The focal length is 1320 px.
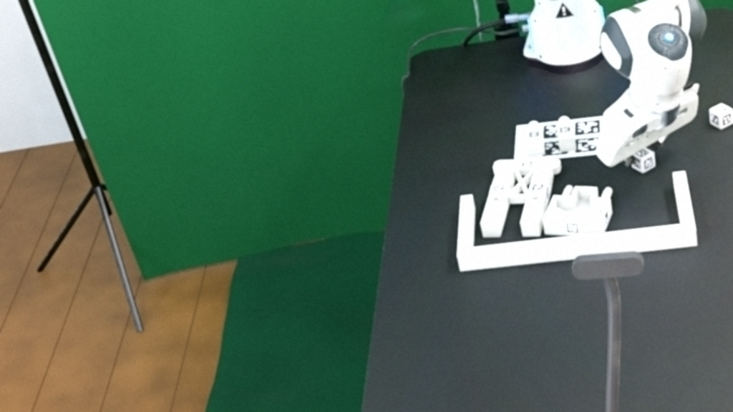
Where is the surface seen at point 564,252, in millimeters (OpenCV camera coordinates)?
(328, 78, 2190)

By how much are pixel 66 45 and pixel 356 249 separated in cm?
94.2

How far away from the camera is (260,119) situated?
11.344 ft

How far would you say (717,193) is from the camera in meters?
2.261

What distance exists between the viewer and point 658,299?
6.792 ft

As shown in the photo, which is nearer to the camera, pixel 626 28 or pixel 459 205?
pixel 626 28

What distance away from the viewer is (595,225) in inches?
87.23

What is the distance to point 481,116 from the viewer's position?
262.8 cm

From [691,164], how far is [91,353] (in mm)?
1795

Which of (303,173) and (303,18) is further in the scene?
(303,173)

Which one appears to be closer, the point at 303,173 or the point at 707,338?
the point at 707,338

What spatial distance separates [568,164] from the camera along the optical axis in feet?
7.968

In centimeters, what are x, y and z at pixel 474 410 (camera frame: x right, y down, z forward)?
(15.9, 30.4, 195.5)

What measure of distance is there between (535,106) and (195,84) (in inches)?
43.13

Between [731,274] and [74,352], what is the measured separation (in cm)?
198.8

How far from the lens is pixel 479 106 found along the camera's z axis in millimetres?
2661

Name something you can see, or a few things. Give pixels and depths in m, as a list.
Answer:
- white angular tray [591,220]: 2.249 m
- white block [532,144]: 2.456 m

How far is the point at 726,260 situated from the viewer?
2.113 metres
